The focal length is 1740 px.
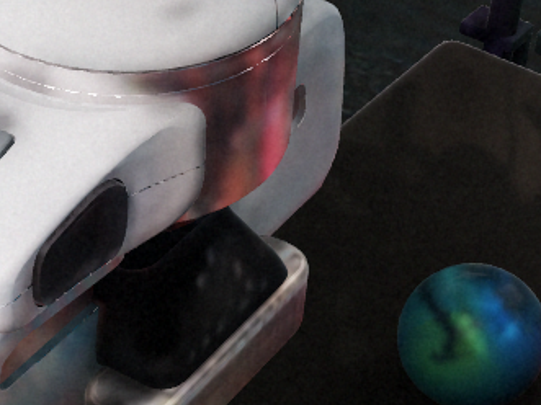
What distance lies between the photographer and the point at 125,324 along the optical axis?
444 mm

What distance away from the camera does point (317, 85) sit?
0.515 meters

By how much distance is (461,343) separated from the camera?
715mm

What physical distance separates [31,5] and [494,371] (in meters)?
0.380

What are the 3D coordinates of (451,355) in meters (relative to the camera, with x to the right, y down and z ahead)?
(0.074, 0.063, 0.717)

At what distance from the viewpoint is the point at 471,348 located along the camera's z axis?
28.15 inches

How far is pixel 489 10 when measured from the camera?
97.3 cm

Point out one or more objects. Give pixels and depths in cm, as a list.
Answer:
- blue green ball (474,360): 71.5 cm

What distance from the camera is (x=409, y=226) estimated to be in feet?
2.803

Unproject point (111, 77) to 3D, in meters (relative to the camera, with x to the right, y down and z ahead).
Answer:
(-0.035, -0.028, 0.388)

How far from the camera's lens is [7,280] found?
14.60 inches

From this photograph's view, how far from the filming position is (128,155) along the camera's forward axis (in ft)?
1.274
